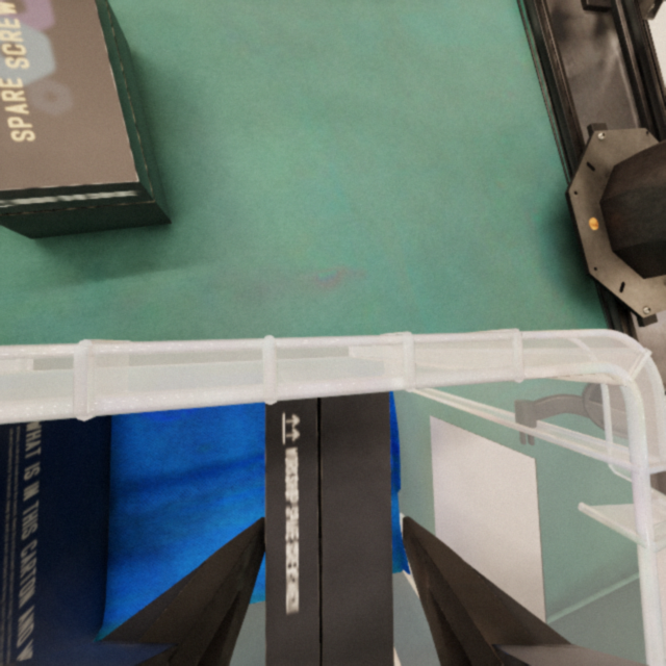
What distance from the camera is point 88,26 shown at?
145mm

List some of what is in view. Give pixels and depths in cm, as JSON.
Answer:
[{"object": "black box", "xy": [364, 549], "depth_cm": 10.4}]

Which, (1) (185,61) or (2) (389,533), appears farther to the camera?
(1) (185,61)

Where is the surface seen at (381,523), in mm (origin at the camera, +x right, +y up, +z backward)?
(20, -80, -106)

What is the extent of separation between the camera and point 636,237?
0.24 m

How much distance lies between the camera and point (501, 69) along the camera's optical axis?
0.942 feet

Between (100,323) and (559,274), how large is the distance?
441mm

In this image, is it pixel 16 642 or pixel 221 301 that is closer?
pixel 16 642

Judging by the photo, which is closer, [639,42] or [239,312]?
[239,312]

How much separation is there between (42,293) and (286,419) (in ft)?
0.68

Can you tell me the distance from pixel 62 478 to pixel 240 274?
0.15 m

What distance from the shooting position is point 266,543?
95 millimetres

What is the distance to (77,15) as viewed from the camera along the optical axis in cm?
14.4

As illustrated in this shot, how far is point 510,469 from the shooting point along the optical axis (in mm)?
108

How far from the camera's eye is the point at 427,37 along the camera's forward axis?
10.45 inches

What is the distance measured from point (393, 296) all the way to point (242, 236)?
141 millimetres

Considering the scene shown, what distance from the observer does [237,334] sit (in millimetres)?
203

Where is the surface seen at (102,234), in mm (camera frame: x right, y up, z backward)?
(-168, 72, -185)
